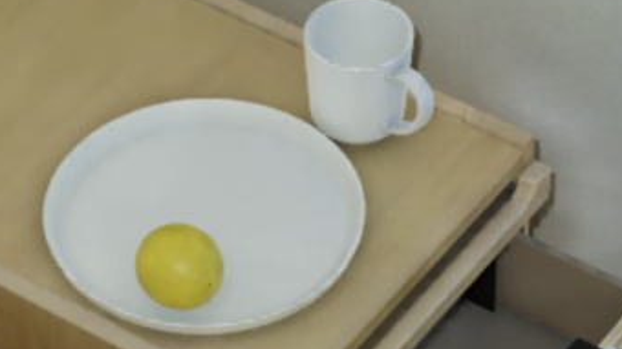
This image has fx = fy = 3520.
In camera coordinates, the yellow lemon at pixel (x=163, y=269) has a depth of 2.8 metres.
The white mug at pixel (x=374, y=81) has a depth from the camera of 2.9 metres.
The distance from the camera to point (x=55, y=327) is 2.8 metres.
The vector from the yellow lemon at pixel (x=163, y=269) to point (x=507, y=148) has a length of 0.4 metres.
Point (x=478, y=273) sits 2.9 metres from the camera.
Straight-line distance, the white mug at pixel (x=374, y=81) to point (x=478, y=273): 0.2 metres.
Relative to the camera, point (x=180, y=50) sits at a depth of 3.1 metres.
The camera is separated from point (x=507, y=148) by 3.0 metres.
